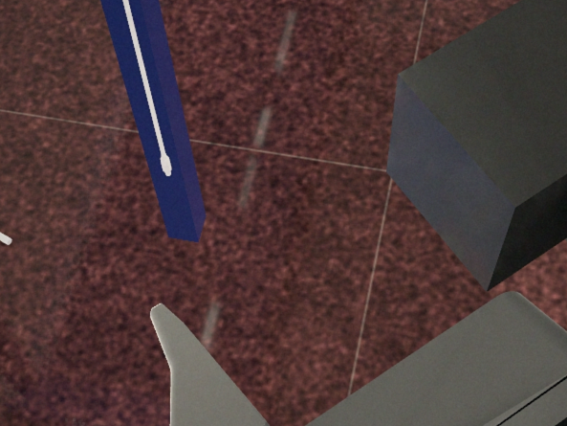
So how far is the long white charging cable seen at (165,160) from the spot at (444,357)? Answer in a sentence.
As the crow flies, the long white charging cable seen at (165,160) to the spot at (444,357) is 805 millimeters.
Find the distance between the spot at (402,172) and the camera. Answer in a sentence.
From where the picture was taken, the spot at (402,172) is about 156 millimeters away.
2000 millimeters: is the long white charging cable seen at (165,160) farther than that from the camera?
no
